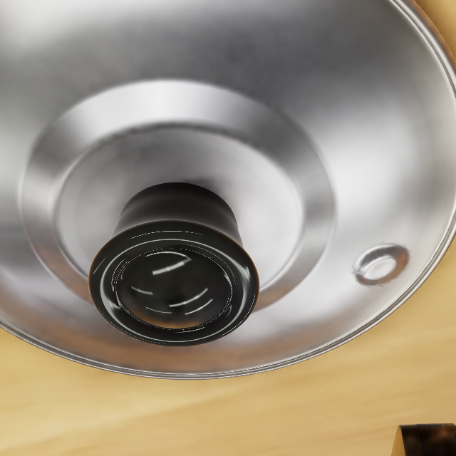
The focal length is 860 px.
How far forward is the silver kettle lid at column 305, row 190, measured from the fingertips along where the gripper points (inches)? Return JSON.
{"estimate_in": 1.6}
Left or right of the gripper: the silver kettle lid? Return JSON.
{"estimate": "right"}
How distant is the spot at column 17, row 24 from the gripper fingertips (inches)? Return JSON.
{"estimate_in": 2.4}
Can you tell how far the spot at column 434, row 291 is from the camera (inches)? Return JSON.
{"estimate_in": 6.6}
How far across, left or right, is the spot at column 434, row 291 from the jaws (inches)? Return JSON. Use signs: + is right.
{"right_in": 1.8}
